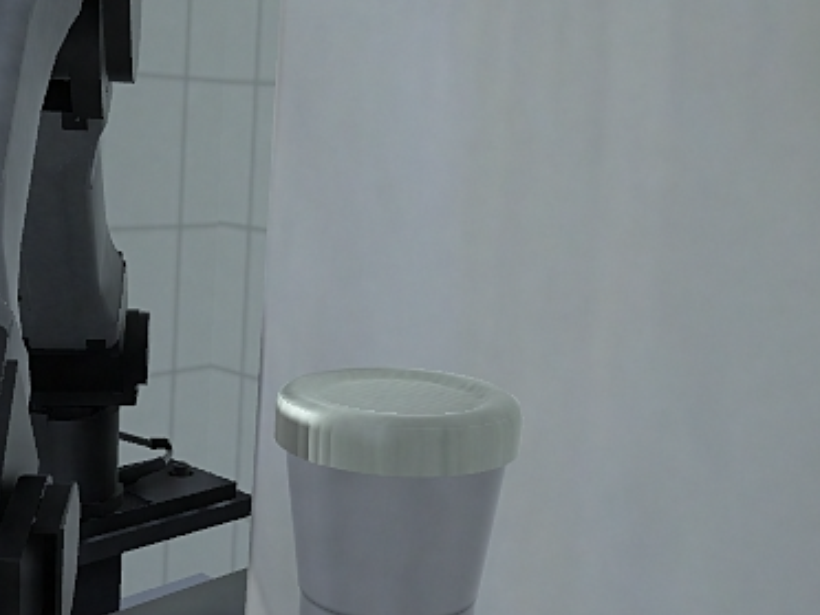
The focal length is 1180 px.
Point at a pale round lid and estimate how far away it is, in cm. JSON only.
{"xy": [470, 411], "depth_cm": 29.2}
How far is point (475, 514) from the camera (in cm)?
29.2
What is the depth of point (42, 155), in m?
0.498
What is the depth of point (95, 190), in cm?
54.5
